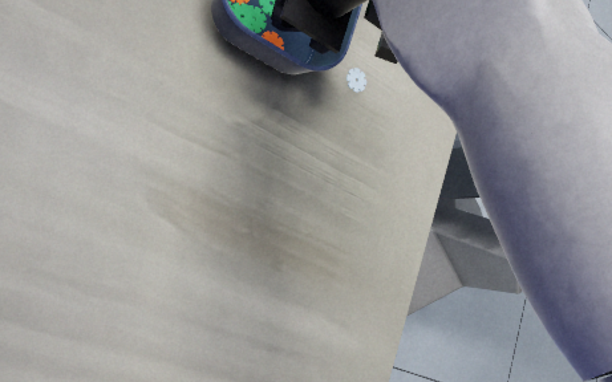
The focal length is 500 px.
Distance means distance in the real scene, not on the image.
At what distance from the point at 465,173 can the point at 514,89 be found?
0.692 metres

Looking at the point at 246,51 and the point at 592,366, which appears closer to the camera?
the point at 592,366

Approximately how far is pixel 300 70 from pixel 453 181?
46.9 centimetres

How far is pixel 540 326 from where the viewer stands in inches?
80.36

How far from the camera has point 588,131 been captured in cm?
21.1

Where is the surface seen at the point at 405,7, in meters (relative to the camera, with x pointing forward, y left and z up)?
(0.304, -0.061, 0.112)

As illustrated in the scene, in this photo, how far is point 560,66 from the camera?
0.231 metres

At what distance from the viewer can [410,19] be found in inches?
11.76

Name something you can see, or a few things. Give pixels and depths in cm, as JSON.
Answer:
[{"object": "pale notched disc", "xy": [357, 86], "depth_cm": 67.7}]

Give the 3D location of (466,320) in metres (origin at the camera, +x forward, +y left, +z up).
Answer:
(1.822, -0.591, -0.476)

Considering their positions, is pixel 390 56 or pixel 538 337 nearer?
pixel 390 56

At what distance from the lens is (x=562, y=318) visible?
212 mm

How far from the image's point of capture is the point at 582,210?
0.667ft

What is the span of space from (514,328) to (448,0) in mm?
1946

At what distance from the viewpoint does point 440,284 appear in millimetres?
1134

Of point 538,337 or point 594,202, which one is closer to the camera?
point 594,202

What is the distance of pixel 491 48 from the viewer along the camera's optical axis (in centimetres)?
25.7

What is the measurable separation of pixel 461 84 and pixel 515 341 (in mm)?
1955
